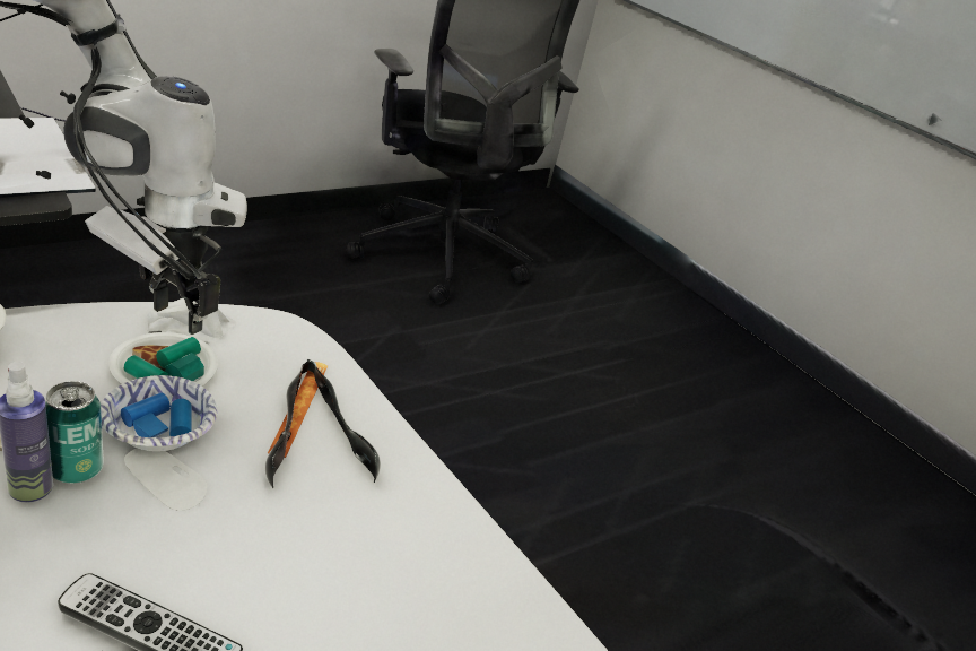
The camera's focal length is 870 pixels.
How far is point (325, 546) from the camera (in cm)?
107.7
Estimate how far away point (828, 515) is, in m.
2.463
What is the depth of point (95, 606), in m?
0.924
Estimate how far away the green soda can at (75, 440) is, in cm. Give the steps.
Physical size ≈ 12.7 cm
Edge pixels: (70, 381), (80, 482)
Apparent size = √((80 − 70)² + (482 − 381)²) = 101 px
Depth = focal length × physical size / apparent size = 870 × 12.7 / 101 = 109.4 cm
